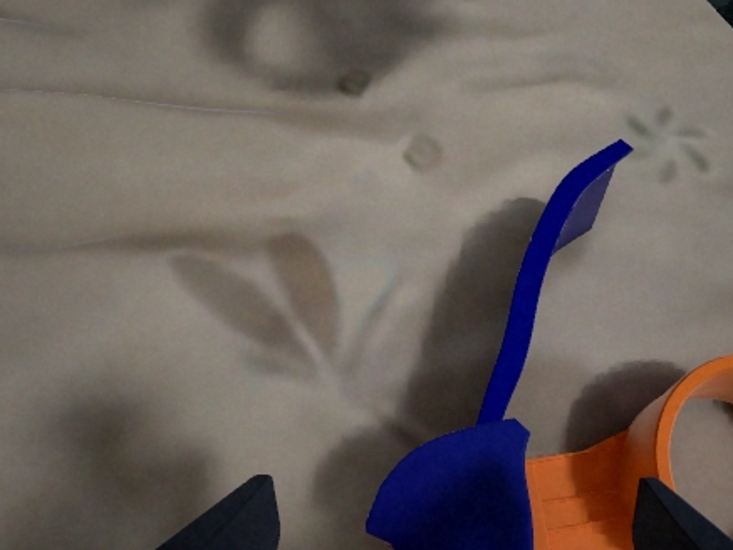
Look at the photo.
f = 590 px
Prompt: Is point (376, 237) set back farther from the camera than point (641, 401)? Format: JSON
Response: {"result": true}

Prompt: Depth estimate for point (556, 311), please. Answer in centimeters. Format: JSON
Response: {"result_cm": 22.4}

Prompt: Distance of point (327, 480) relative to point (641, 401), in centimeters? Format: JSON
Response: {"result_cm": 11.5}

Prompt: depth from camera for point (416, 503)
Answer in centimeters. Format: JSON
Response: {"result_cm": 14.6}

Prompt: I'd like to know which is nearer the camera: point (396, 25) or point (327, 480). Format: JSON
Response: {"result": "point (327, 480)"}

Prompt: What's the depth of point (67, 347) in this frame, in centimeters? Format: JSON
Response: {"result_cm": 23.9}

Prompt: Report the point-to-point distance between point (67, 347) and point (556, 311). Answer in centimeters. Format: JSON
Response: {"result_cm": 18.3}

